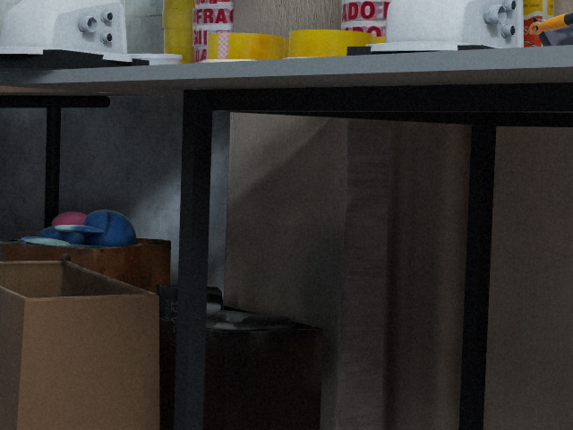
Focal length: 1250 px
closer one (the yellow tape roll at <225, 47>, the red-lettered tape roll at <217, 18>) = yellow tape roll
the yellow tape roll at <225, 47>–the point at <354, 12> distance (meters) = 0.30
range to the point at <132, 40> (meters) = 3.12
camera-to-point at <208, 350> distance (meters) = 2.29
